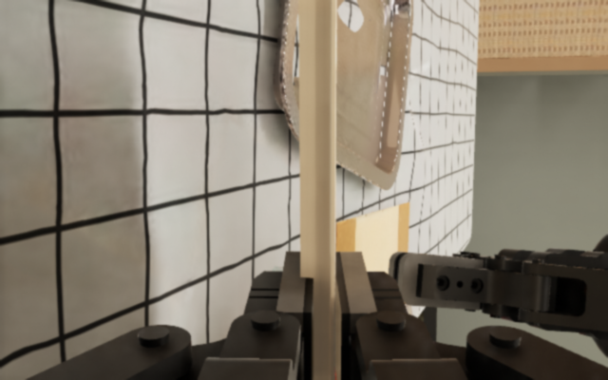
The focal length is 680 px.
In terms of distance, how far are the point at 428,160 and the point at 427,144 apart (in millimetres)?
17

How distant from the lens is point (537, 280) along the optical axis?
277 millimetres

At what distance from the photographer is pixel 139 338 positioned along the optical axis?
11.0 cm

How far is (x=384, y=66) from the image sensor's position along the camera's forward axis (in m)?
0.561

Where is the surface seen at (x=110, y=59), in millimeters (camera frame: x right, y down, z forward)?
(-69, -47, 242)

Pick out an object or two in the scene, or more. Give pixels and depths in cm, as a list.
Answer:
- beige box lid (313, 89): 13.2 cm

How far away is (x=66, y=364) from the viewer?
104 millimetres

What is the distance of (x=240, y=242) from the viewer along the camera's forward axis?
34.5 centimetres

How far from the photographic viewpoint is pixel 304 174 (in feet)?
0.448

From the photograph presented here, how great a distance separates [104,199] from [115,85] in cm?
4.1

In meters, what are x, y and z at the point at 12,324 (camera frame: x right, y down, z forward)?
(-0.090, 0.041, 0.209)

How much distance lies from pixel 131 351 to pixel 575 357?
0.070 metres

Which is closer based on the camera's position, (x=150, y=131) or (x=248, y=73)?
(x=150, y=131)

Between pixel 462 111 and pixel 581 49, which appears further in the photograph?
pixel 581 49

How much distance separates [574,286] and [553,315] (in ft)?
0.099

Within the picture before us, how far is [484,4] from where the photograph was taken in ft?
5.118

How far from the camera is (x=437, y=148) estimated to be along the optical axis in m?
0.788

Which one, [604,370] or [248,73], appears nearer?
[604,370]
